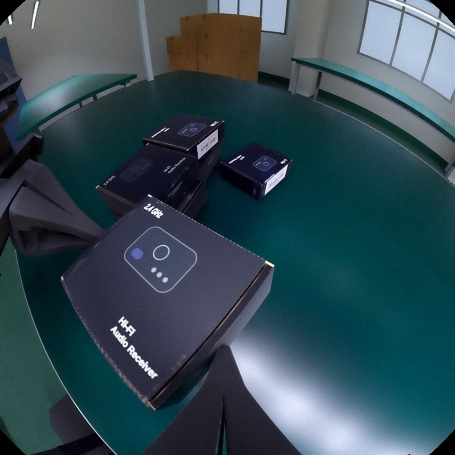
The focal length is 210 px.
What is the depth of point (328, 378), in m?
0.192
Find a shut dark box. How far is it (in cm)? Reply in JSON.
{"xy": [268, 165], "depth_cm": 36.3}
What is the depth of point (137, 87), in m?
0.835
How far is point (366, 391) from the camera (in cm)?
17.2
